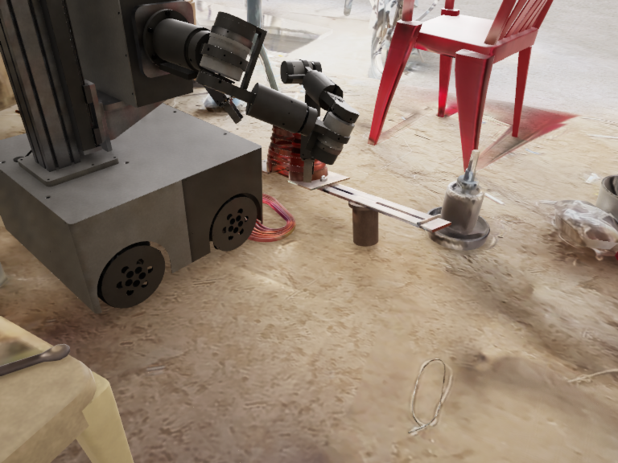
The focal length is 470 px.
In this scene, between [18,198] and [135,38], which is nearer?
[135,38]

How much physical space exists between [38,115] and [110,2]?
11.98 inches

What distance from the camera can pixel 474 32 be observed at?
1.890m

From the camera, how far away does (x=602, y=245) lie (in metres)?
1.550

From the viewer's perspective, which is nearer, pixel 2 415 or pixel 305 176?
pixel 2 415

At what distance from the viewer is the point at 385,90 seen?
6.525 ft

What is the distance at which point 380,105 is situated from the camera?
2.036 meters

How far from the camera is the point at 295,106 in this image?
3.414ft

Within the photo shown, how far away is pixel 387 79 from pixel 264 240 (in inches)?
36.53

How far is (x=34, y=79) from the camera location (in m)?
1.048

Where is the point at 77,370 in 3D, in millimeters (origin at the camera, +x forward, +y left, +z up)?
(609, 298, -179)

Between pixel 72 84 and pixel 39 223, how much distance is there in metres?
0.345

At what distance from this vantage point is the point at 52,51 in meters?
1.053

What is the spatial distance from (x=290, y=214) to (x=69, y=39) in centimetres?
84.0

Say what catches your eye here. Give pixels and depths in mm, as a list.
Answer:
- crumpled wrapper (591, 218): 1558 mm
- grey motor (457, 206): 1486 mm
- red copper wire coil (259, 229): 1554 mm
- red chair (451, 38): 1783 mm

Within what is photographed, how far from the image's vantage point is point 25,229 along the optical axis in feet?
4.177

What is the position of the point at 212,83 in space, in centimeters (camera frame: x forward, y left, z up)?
(96.4, 19.6, 30.1)

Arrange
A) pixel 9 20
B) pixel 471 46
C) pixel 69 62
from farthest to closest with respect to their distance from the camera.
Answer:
pixel 471 46 > pixel 69 62 > pixel 9 20
